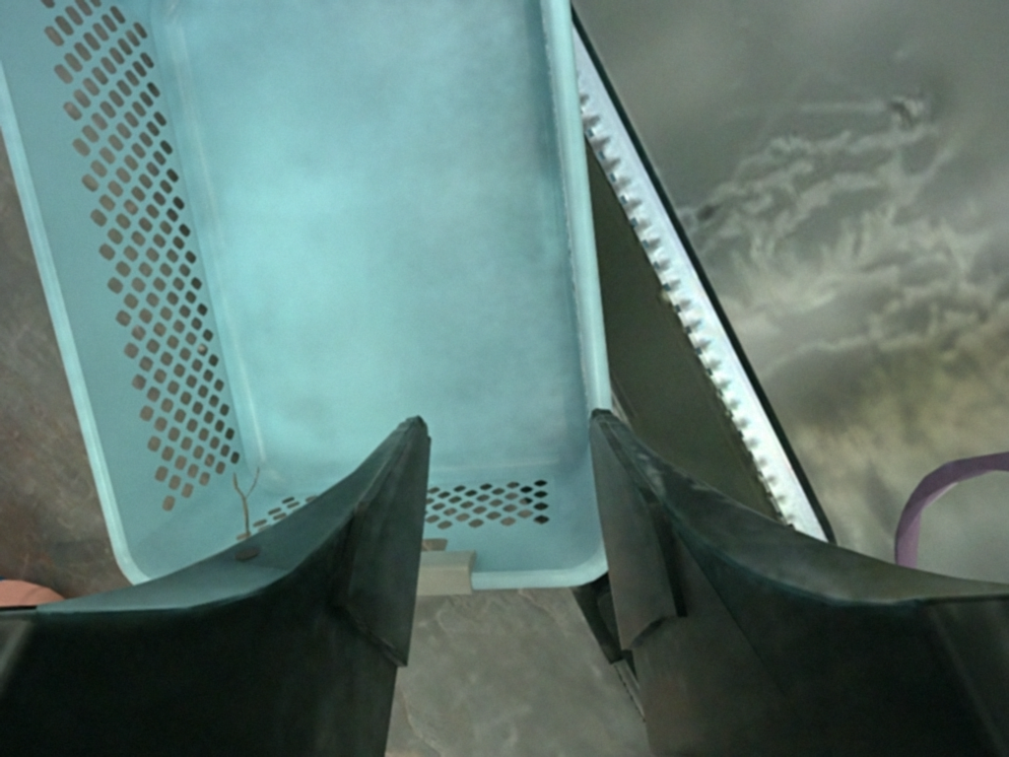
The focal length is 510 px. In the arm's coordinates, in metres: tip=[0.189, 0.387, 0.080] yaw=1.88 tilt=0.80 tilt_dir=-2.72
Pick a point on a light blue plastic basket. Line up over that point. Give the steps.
Light blue plastic basket: at (367, 350)
Spot straight below the gripper: (537, 353)
Gap right in the picture ≈ -0.093 m
Gap up in the picture ≈ 0.005 m
Picture right, in the arm's axes = (cos(yaw), sin(yaw)) = (cos(1.88), sin(1.88)) = (-0.304, 0.953)
Picture up, in the arm's axes = (-sin(yaw), cos(yaw)) = (-0.953, -0.304)
Move = gap right * picture right + gap up * picture up = -0.093 * (-0.304, 0.953) + 0.005 * (-0.953, -0.304) = (0.024, -0.090) m
New position = tip + move = (0.189, 0.387) + (0.024, -0.090) = (0.213, 0.297) m
Distance to move = sqrt(0.024^2 + (-0.090)^2) = 0.093 m
Lined up to begin with (within 0.02 m)? 0.093 >= 0.02, so no
